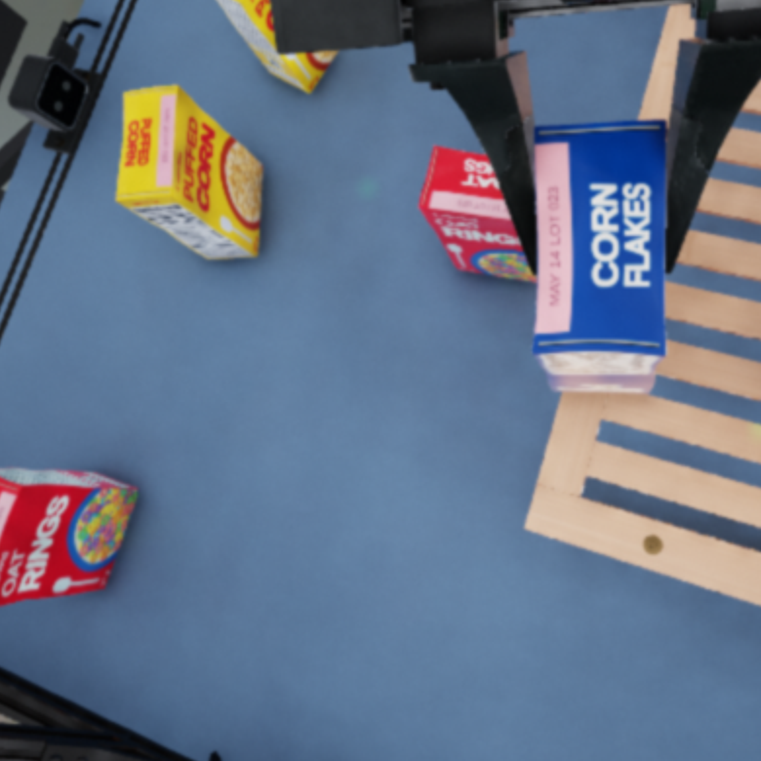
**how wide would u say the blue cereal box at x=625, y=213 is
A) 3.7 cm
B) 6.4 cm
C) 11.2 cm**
A) 3.7 cm

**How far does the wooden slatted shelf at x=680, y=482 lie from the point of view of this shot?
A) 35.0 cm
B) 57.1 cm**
A) 35.0 cm

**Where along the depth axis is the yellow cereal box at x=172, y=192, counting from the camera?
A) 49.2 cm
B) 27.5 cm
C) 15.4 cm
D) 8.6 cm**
A) 49.2 cm

